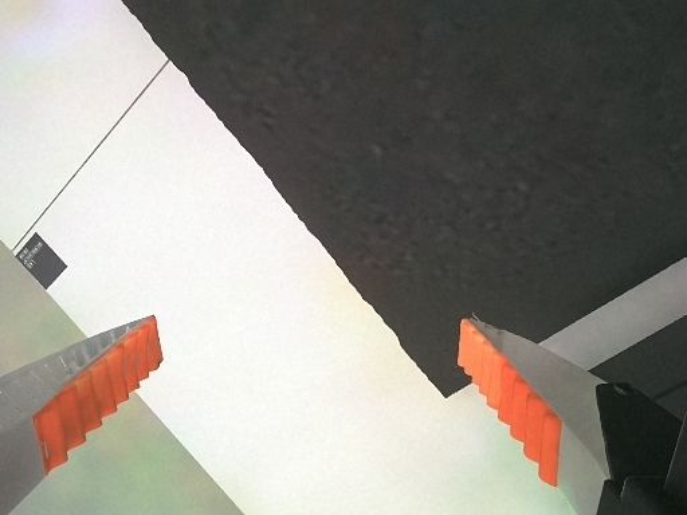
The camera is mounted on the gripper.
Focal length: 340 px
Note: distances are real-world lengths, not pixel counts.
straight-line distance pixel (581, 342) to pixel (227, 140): 32.6 cm
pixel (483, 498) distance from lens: 30.5 cm
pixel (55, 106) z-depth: 29.7 cm
